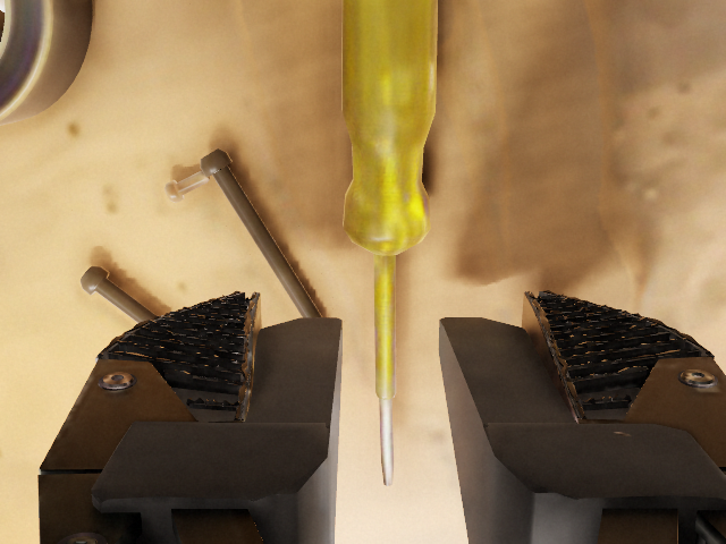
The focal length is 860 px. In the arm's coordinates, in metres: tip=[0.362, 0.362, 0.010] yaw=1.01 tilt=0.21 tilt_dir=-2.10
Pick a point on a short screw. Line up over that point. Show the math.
Short screw: at (193, 181)
Where the gripper would land: (404, 308)
Error right in the picture ≈ -0.049 m
Error up in the picture ≈ 0.029 m
Picture right, in the arm's axes = (cos(yaw), sin(yaw)) = (cos(1.01), sin(1.01)) = (0.532, 0.847)
Picture up, in the arm's axes = (-sin(yaw), cos(yaw)) = (-0.847, 0.532)
Move = error right × picture right + error up × picture up = -0.049 × (0.532, 0.847) + 0.029 × (-0.847, 0.532) = (-0.051, -0.026) m
Target = tip + move = (0.362, 0.362) + (-0.051, -0.026) = (0.311, 0.336) m
Length of the move = √((-0.051)² + (-0.026)²) = 0.057 m
Lined up before the move (within 0.02 m)? 0.057 ≥ 0.02, so no
